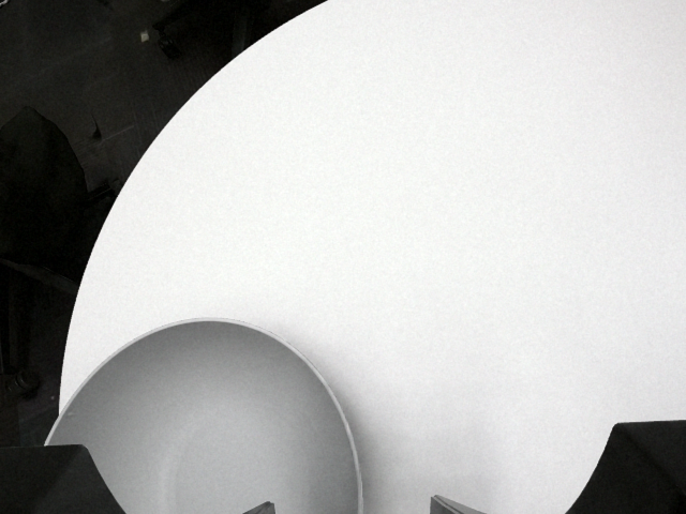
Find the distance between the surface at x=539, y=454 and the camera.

Roughly 0.244 m.

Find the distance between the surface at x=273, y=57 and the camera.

Roughly 0.391 m.

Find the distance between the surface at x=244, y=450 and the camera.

Roughly 0.274 m.

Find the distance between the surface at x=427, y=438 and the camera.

Roughly 0.259 m.

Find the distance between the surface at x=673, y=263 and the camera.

Roughly 0.264 m.

